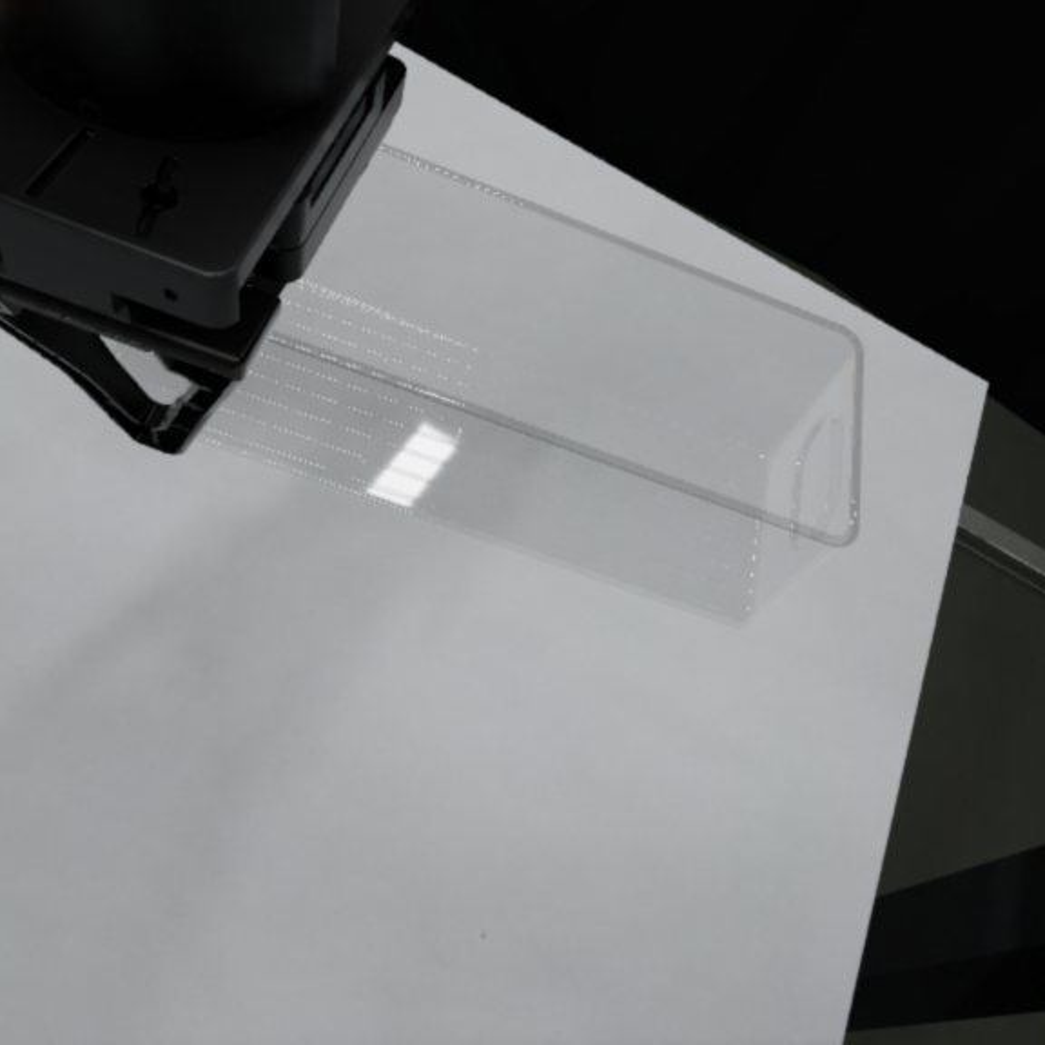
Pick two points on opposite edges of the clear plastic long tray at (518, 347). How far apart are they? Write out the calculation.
Physical span ≈ 12.1 cm
Endpoints: (456, 531), (564, 214)
Apparent span = sqrt((564 - 456)^2 + (531 - 214)^2) = 335 px
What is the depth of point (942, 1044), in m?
0.967
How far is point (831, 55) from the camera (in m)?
1.347
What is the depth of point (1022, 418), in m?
1.575
